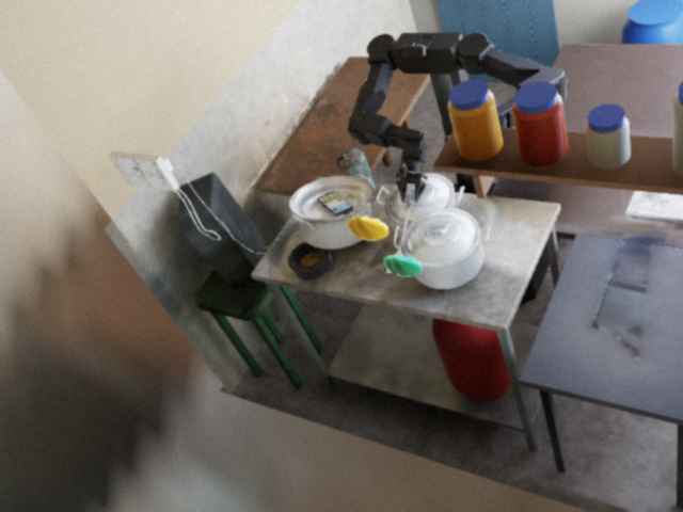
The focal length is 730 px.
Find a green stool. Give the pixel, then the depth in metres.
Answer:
[216, 288], 3.380 metres

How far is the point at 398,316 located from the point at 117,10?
1.870 metres

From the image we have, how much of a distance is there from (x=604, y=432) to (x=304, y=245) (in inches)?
57.67

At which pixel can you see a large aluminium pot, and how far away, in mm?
(453, 276), 2471 mm

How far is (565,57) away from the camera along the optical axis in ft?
11.825

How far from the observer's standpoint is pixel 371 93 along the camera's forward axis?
286.3 centimetres

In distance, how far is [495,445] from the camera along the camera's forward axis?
314.2 centimetres

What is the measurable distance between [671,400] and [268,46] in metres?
2.448

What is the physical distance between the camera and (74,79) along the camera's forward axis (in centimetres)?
271.3

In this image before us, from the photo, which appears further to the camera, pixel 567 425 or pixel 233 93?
pixel 233 93

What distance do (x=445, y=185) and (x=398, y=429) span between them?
1.226 m

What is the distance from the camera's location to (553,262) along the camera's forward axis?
9.541 ft

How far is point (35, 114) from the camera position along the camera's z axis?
2601 millimetres

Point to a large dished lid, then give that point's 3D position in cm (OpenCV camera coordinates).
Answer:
(352, 190), at (4.5, -26.4, 293.8)

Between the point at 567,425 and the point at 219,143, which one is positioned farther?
the point at 219,143

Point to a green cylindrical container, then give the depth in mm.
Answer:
(353,159), 2952 mm

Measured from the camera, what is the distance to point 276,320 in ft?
13.219

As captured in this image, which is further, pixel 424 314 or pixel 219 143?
pixel 219 143

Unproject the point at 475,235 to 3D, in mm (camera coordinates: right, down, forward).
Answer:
(455, -71, 2477)

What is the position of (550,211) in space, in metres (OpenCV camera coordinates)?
(0.771, -0.164, 2.698)

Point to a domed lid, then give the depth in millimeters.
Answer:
(435, 246), 2454 millimeters

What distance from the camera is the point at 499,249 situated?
2.652 m
